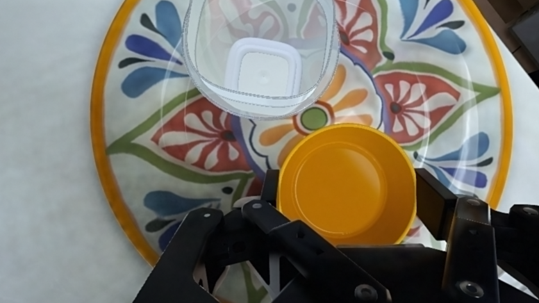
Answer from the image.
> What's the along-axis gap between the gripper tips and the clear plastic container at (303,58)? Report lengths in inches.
Around 1.7 in.
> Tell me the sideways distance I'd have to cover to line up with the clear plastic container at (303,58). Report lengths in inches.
0.8 in left.
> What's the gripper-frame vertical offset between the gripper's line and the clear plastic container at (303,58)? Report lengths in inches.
2.5 in up.
